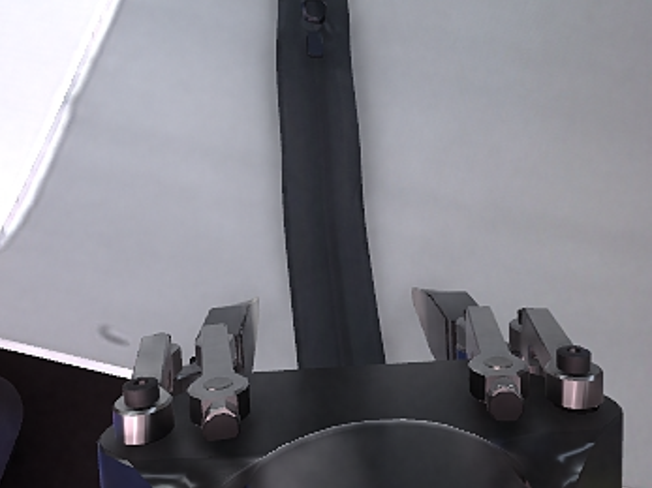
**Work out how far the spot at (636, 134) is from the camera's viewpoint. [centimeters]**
~26.3 centimetres

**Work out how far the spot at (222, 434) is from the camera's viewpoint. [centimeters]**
~11.3 centimetres

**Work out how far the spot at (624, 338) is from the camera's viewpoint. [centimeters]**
~23.4 centimetres

